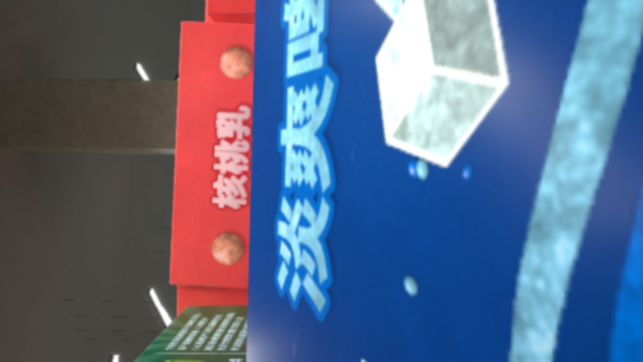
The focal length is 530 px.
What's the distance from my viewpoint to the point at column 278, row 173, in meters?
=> 0.277m.
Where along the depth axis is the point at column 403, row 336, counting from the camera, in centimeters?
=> 18.6cm.
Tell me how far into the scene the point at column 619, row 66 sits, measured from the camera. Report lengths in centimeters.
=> 11.8cm.
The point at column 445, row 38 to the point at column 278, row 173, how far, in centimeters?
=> 13.2cm.
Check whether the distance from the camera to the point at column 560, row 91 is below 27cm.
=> Yes.
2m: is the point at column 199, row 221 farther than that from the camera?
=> No.
